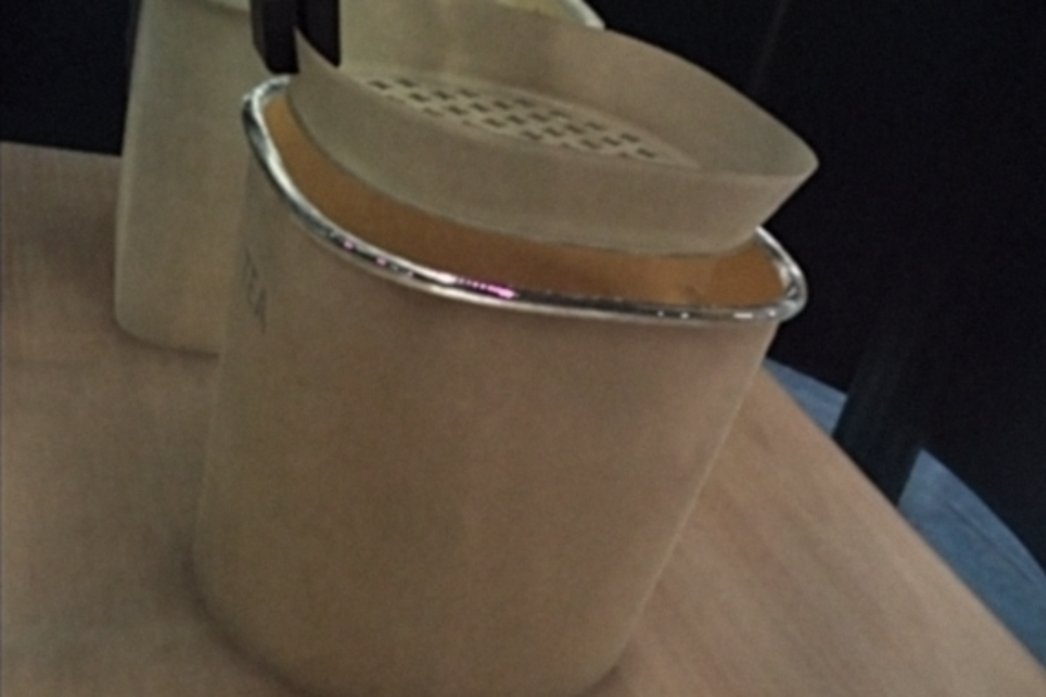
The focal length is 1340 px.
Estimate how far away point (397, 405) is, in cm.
30.8
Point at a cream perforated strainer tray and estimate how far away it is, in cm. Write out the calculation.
Position in the image: (640, 182)
Opposite edges: (300, 68), (792, 192)
Size in pixels = √((792 − 300)² + (192 − 68)²) = 507 px
True size ≈ 11.7 cm
Distance = focal length × true size ÷ size in pixels = 1340 × 11.7 ÷ 507 = 30.9 cm
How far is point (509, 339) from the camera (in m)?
0.304
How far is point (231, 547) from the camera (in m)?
0.352
